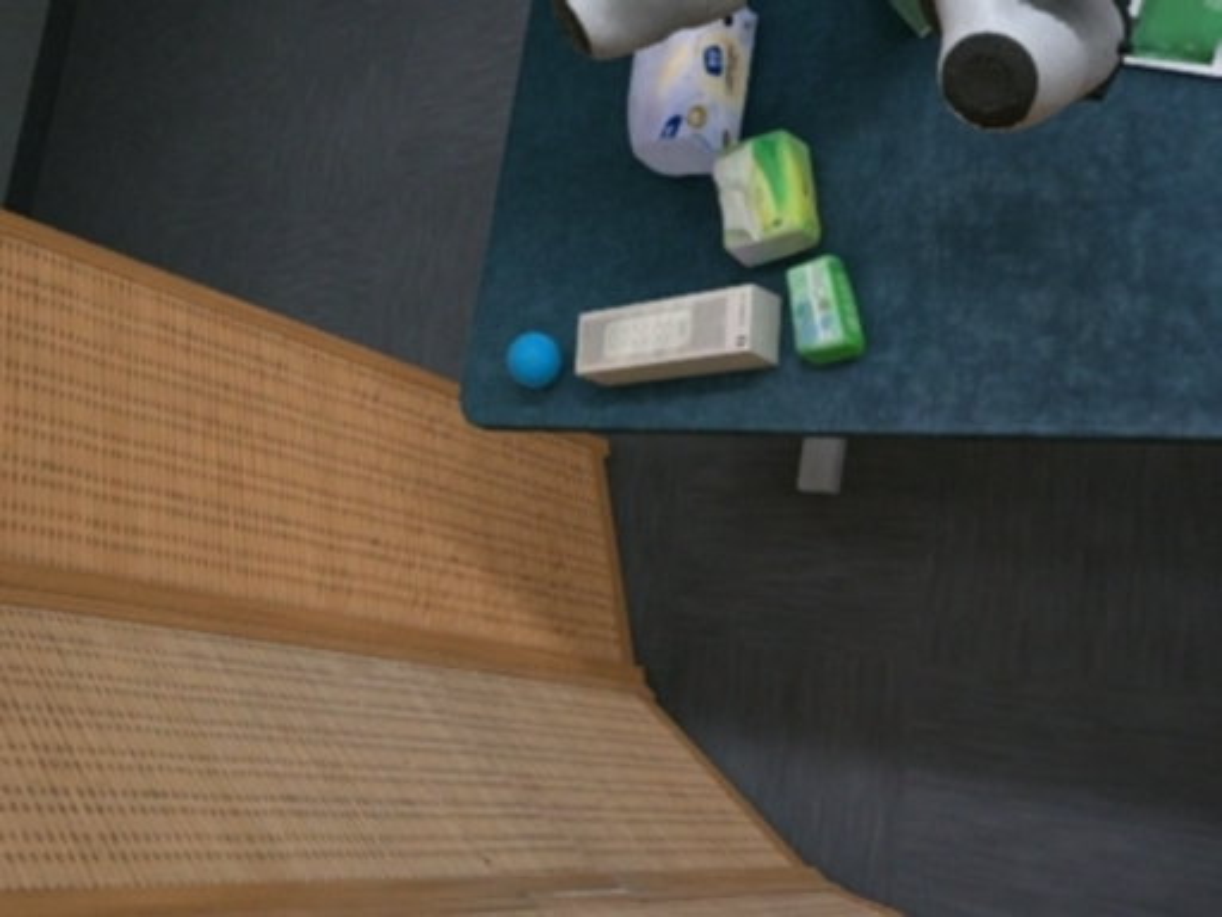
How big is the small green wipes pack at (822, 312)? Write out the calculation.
True span ≈ 11.6 cm
Edges: (811, 260), (833, 360)
Span in the image = √((833 − 811)² + (360 − 260)²) = 102 px
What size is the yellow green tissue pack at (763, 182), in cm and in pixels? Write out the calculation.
True span ≈ 14.0 cm
Edges: (756, 136), (775, 257)
Span in the image = √((775 − 756)² + (257 − 136)²) = 122 px
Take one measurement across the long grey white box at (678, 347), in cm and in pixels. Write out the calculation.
True span ≈ 9.2 cm
Edges: (673, 298), (682, 376)
Span in the image = √((682 − 673)² + (376 − 298)²) = 79 px
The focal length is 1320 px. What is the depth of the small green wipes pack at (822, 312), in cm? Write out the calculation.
Depth = focal length × true span ÷ span in the image = 1320 × 11.6 ÷ 102 = 150.1 cm
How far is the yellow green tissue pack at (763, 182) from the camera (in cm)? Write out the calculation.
Depth = focal length × true span ÷ span in the image = 1320 × 14.0 ÷ 122 = 151.5 cm
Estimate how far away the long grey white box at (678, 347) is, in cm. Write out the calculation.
Depth = focal length × true span ÷ span in the image = 1320 × 9.2 ÷ 79 = 153.7 cm
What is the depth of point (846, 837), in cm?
211.9
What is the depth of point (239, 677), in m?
1.618
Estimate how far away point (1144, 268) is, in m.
1.250
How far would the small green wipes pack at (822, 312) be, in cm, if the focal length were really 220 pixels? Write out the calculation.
Depth = focal length × true span ÷ span in the image = 220 × 11.6 ÷ 102 = 25.0 cm
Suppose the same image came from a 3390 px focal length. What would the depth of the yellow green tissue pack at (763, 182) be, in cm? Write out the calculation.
Depth = focal length × true span ÷ span in the image = 3390 × 14.0 ÷ 122 = 389.0 cm
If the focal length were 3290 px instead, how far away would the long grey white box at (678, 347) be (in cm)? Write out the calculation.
Depth = focal length × true span ÷ span in the image = 3290 × 9.2 ÷ 79 = 383.1 cm
